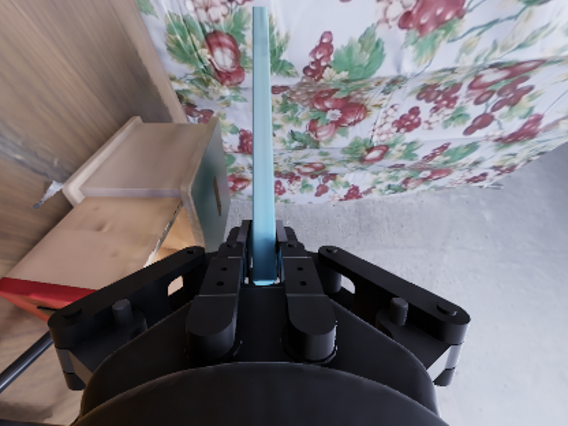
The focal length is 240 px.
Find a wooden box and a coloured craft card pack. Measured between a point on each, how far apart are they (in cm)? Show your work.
Wooden box: pixel (200, 169), depth ≈ 22.5 cm
Coloured craft card pack: pixel (264, 232), depth ≈ 13.0 cm
Offset in the image plane ≈ 7.9 cm
Depth offset = 22.5 − 13.0 = 9.5 cm
Straight-line distance = √(offset in the image plane² + depth offset²) = √(7.9² + 9.5²) = 12.4 cm
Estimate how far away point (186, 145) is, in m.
0.264
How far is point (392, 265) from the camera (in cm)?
81.2
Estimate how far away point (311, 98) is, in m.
0.481
